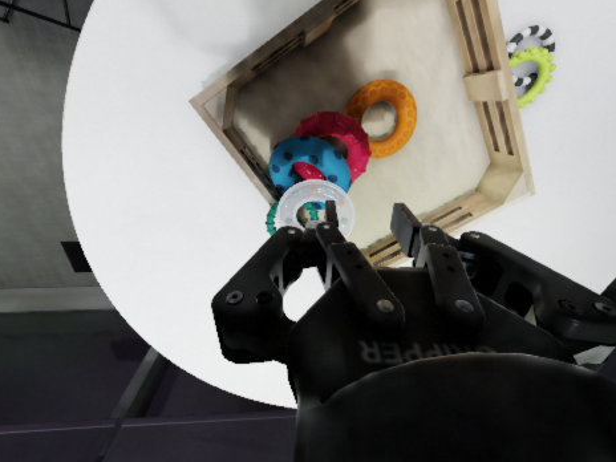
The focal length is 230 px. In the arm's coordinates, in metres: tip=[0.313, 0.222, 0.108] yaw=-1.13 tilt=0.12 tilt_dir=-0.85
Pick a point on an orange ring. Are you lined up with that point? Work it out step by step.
Orange ring: at (353, 108)
Where the gripper would land: (342, 178)
Error right in the picture ≈ 0.021 m
Error up in the picture ≈ 0.065 m
Picture right, in the arm's axes = (cos(yaw), sin(yaw)) = (cos(-1.13), sin(-1.13)) = (0.427, -0.904)
Picture up, in the arm's axes = (-sin(yaw), cos(yaw)) = (0.904, 0.427)
Move = error right · picture right + error up · picture up = 0.021 · (0.427, -0.904) + 0.065 · (0.904, 0.427) = (0.068, 0.009) m
Target = tip + move = (0.313, 0.222) + (0.068, 0.009) = (0.381, 0.231) m
Distance to move = √(0.068² + 0.009²) = 0.069 m
Lined up (within 0.02 m)? 0.069 ≥ 0.02, so no
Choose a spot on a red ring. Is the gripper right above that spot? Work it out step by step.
Red ring: at (360, 148)
Where the gripper would land: (342, 178)
Error right in the picture ≈ 0.024 m
Error up in the picture ≈ 0.026 m
Picture right, in the arm's axes = (cos(yaw), sin(yaw)) = (cos(-1.13), sin(-1.13)) = (0.427, -0.904)
Picture up, in the arm's axes = (-sin(yaw), cos(yaw)) = (0.904, 0.427)
Move = error right · picture right + error up · picture up = 0.024 · (0.427, -0.904) + 0.026 · (0.904, 0.427) = (0.034, -0.011) m
Target = tip + move = (0.313, 0.222) + (0.034, -0.011) = (0.347, 0.211) m
Distance to move = √(0.034² + (-0.011)²) = 0.036 m
Lined up (within 0.02 m)? 0.036 ≥ 0.02, so no
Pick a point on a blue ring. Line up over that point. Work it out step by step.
Blue ring: at (290, 145)
Where the gripper would land: (342, 178)
Error right in the picture ≈ -0.051 m
Error up in the picture ≈ 0.032 m
Picture right, in the arm's axes = (cos(yaw), sin(yaw)) = (cos(-1.13), sin(-1.13)) = (0.427, -0.904)
Picture up, in the arm's axes = (-sin(yaw), cos(yaw)) = (0.904, 0.427)
Move = error right · picture right + error up · picture up = -0.051 · (0.427, -0.904) + 0.032 · (0.904, 0.427) = (0.007, 0.060) m
Target = tip + move = (0.313, 0.222) + (0.007, 0.060) = (0.320, 0.282) m
Distance to move = √(0.007² + 0.060²) = 0.060 m
Lined up already (within 0.02 m)? 0.060 ≥ 0.02, so no
